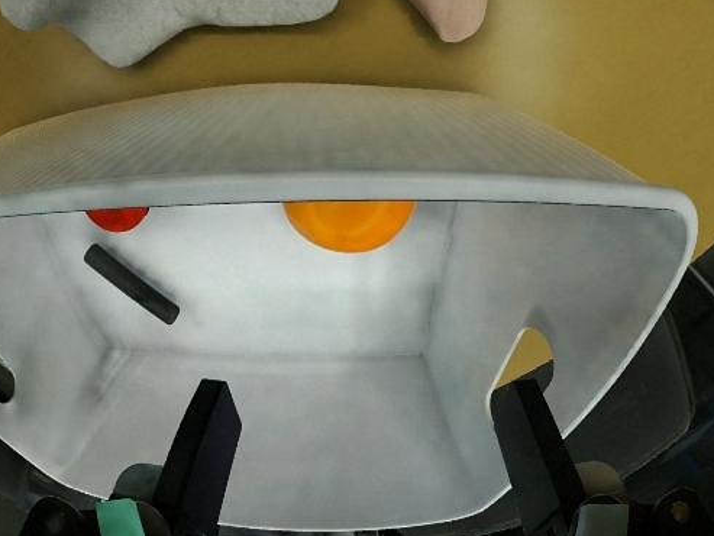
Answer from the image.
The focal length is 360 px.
Q: Test item: indicate whether pixel (525, 145) is located left or right of the gripper.
A: right
Q: What distance is pixel (12, 415) from the camera at in millimetres?
A: about 168 millimeters
Q: lateral/vertical alignment correction for pixel (679, 58)
(in millimetres)
A: 254 millimeters right / 129 millimeters up
Q: Pixel (12, 415), relative to the gripper: left side or right side?
A: left
Q: Tell me how far into the scene pixel (525, 145) sits, measured from the camera. (in millimetres)
A: about 98 millimeters
